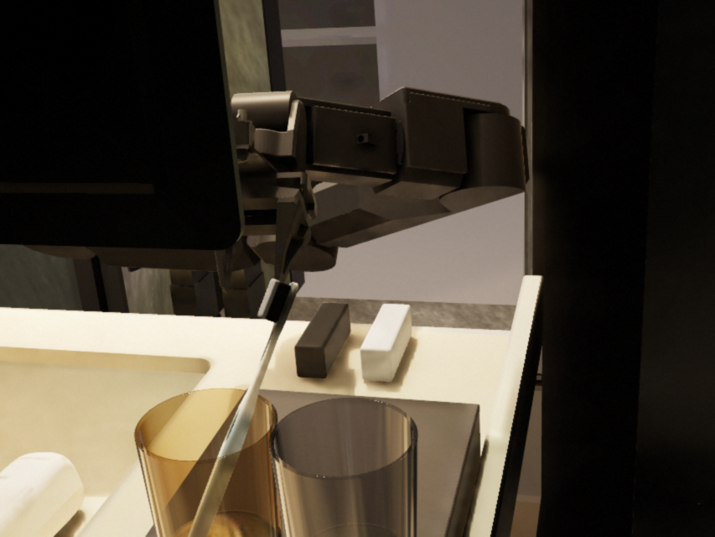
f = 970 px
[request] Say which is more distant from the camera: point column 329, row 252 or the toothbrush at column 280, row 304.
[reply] Point column 329, row 252
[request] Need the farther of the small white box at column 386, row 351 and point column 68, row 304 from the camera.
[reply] Point column 68, row 304
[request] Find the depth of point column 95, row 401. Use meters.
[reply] 1.031 meters
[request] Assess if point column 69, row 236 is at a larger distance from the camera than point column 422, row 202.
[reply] No
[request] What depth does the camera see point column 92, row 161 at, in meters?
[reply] 0.411 meters
